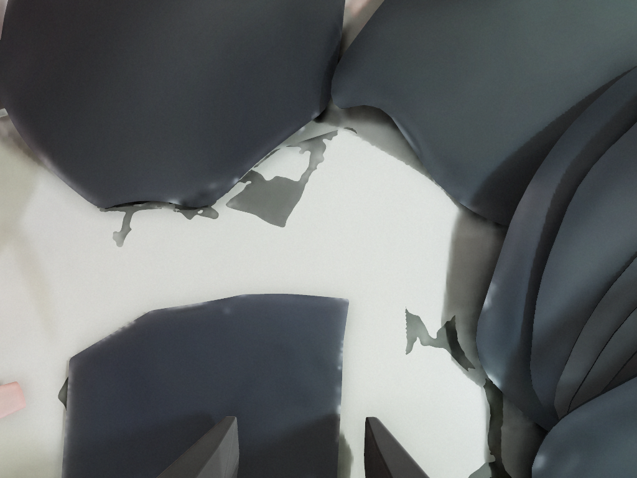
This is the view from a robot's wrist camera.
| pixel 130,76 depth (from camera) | 128 millimeters |
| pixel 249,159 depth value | 136 millimeters |
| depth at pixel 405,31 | 133 millimeters |
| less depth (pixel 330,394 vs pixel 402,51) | pixel 330,394 |
